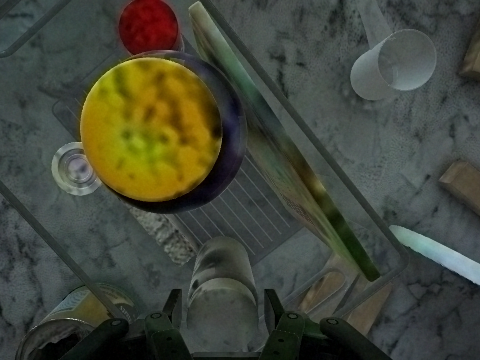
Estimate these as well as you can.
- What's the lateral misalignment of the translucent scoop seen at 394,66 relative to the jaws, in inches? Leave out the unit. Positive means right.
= 6
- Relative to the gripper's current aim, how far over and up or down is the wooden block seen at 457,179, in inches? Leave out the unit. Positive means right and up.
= [9, 3]
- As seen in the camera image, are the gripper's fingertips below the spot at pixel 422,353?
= no
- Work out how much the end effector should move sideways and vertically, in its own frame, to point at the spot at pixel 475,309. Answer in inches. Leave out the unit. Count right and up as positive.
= [10, -2]
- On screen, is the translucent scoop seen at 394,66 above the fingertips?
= yes
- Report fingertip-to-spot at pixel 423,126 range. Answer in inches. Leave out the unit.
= 10
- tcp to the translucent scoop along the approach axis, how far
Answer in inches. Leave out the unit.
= 3
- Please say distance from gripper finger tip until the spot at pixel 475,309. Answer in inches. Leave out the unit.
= 11
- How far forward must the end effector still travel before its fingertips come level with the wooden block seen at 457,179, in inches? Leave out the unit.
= 3
